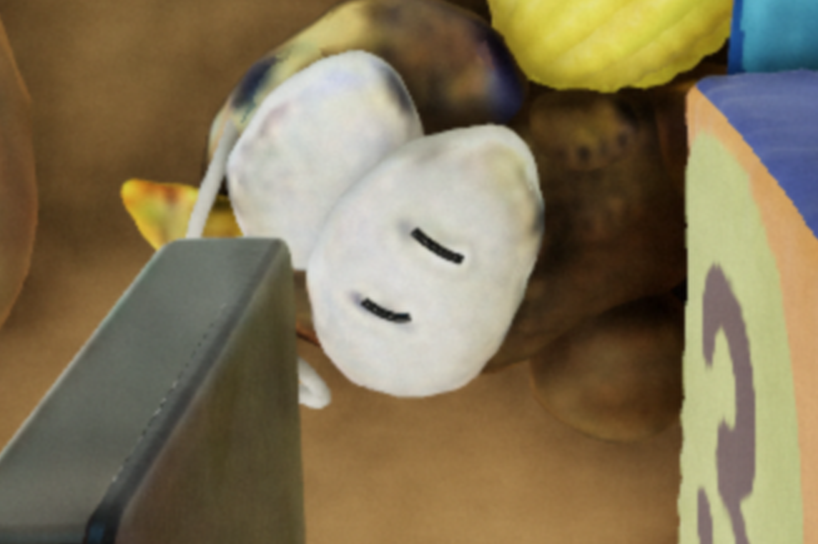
What's the lateral misalignment of the point at (769, 23) relative to the jaws? [m] Tell me briefly. 0.011 m right, approximately.
What is the projected distance from the fingertips to the point at (769, 23) along the approach direction? [m] Tell me briefly. About 0.105 m along the axis.
